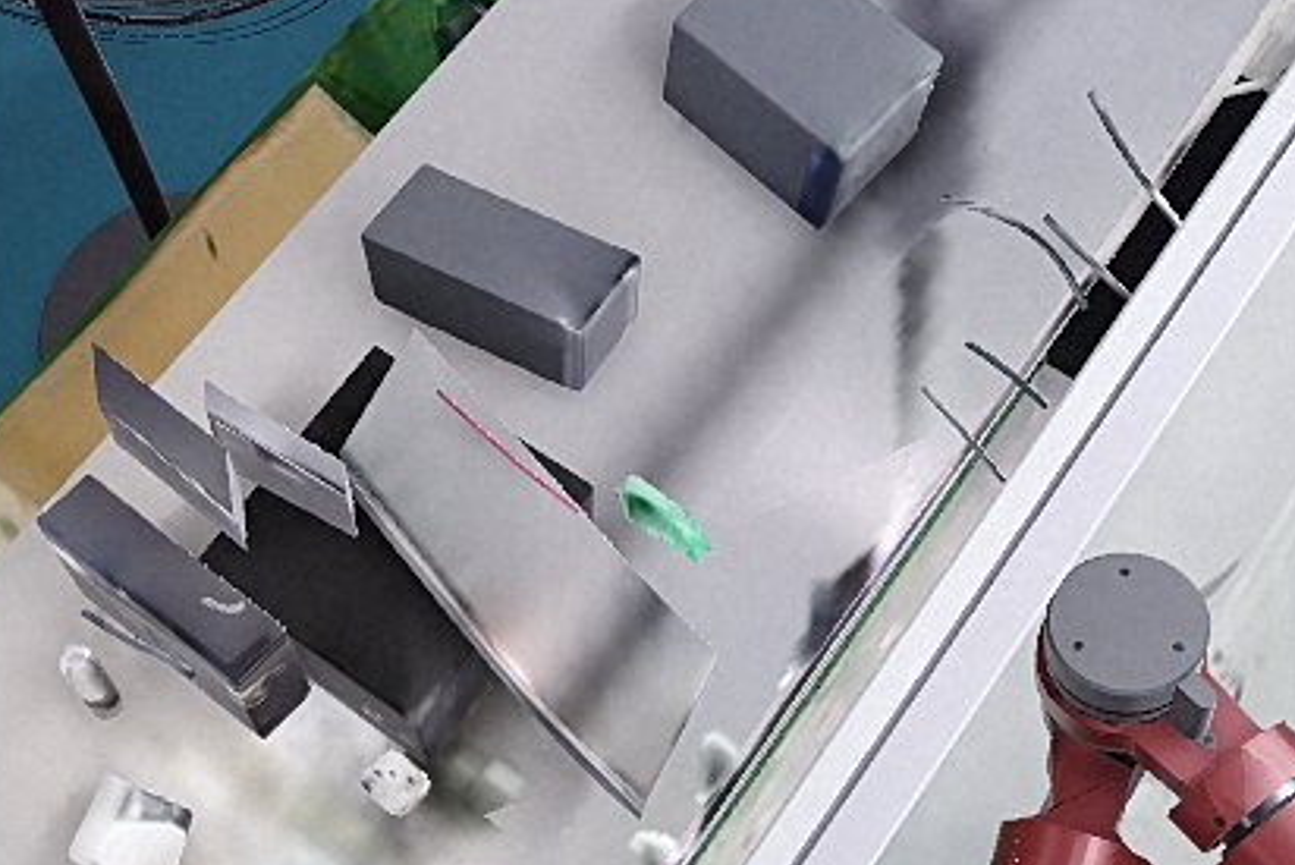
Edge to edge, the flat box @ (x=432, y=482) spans 0.080 m.
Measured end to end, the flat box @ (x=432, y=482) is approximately 0.222 m.
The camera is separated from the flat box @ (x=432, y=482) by 0.716 m.
